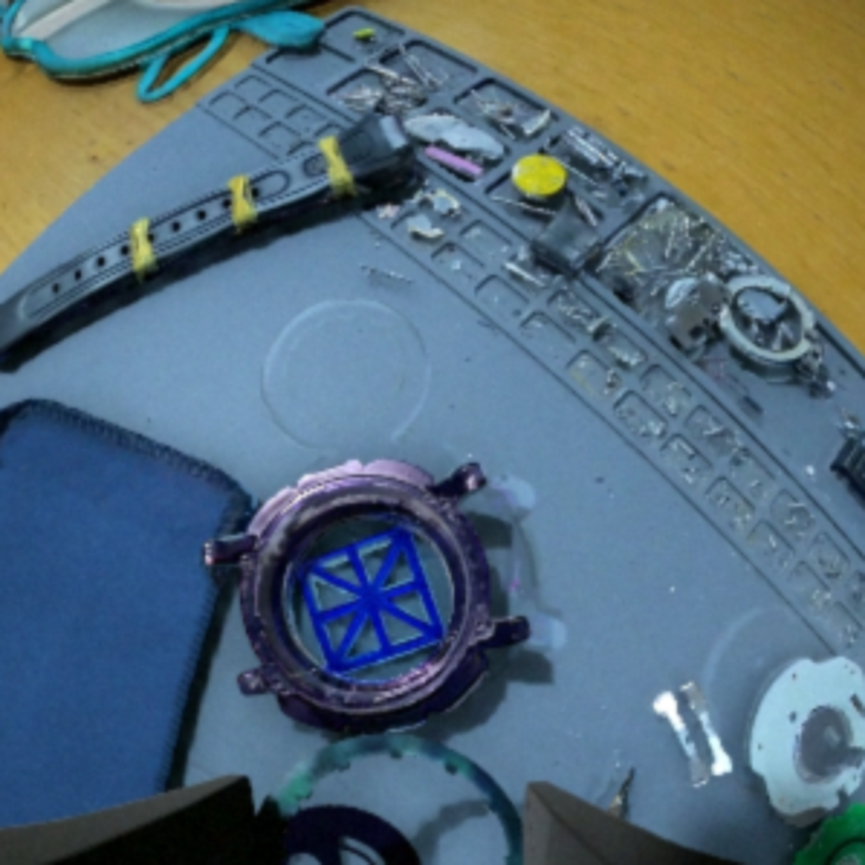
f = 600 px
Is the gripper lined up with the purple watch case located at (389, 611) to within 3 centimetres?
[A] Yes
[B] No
[A] Yes
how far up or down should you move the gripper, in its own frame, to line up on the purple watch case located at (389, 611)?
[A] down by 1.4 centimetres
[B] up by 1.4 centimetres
[B] up by 1.4 centimetres
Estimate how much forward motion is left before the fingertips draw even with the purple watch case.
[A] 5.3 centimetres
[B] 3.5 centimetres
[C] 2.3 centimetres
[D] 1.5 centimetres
[A] 5.3 centimetres
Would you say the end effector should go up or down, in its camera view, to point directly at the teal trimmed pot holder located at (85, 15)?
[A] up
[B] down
[A] up
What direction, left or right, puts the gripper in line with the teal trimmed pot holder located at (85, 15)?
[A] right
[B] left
[B] left
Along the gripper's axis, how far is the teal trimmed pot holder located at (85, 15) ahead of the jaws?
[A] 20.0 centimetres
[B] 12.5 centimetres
[B] 12.5 centimetres
